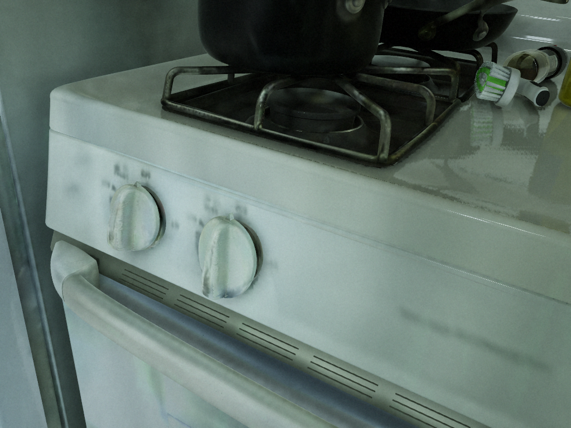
> Judging from the image, how far is the grate seen at 363,80 from the burner knob seen at 231,273?
Approximately 21.4 cm
> What's the distance to pixel 40,29 from the camera position?
Approximately 43.9 cm
> Depth-wise, the grate seen at 363,80 or pixel 398,407: which comes first?
Pixel 398,407
> Which is closer: pixel 324,184, the burner cap seen at 328,110?
Pixel 324,184
> Hey, which is nearer the camera, pixel 236,181 or pixel 200,420?
Pixel 236,181
> Checking: how far is the burner cap seen at 328,110 from pixel 398,407?
Approximately 24.8 cm
